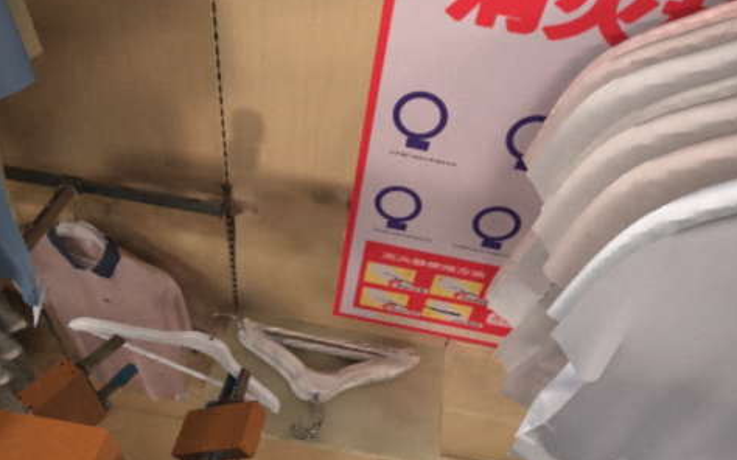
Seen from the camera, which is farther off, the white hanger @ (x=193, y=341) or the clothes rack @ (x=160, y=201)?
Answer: clothes rack
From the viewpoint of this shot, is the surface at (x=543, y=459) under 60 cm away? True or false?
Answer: false
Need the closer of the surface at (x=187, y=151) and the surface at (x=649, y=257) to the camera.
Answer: surface at (x=649, y=257)
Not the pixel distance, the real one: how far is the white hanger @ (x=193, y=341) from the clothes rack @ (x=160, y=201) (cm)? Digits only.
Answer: 32.9
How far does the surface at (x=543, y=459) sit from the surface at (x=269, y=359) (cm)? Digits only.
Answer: 67.7
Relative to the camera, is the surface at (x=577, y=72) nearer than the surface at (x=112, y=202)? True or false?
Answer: true
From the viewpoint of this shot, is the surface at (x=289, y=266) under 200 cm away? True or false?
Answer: true
